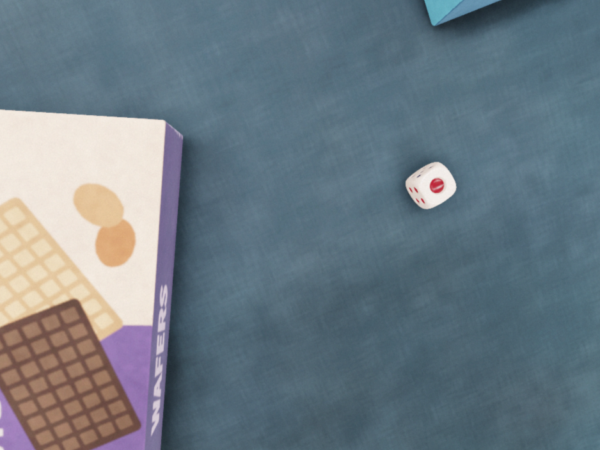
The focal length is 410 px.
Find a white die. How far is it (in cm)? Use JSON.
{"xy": [437, 178], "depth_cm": 20.2}
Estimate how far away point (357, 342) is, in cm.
23.2
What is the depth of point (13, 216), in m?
0.16
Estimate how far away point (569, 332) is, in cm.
24.2
